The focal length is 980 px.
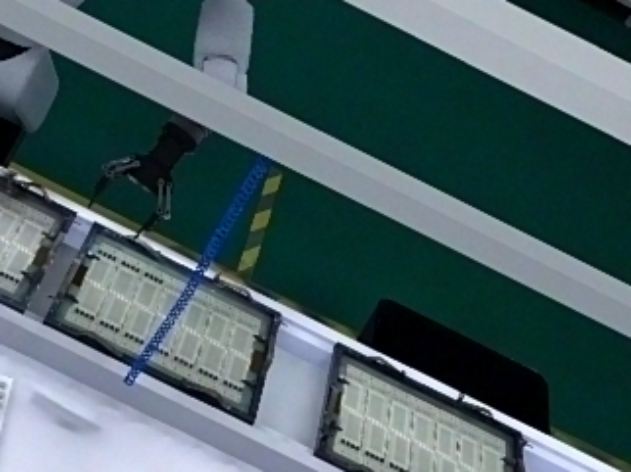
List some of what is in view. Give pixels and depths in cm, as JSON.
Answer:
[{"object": "solder pallet", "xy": [373, 367], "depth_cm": 176.3}]

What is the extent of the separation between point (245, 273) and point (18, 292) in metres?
1.368

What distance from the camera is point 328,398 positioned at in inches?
65.07

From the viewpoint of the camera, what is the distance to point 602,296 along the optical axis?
928 millimetres

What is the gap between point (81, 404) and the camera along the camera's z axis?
149.1 cm

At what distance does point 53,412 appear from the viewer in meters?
1.459

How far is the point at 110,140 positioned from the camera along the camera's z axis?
2.943 meters

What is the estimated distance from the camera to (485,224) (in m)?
0.913

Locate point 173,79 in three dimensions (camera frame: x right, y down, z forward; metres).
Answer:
(-0.124, -0.137, 0.842)

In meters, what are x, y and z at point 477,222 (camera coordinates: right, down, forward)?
(0.142, -0.014, 0.910)

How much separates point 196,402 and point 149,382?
0.261ft

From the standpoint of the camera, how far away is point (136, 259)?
5.451ft

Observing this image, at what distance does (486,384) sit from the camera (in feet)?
7.018

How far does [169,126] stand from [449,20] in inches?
22.01
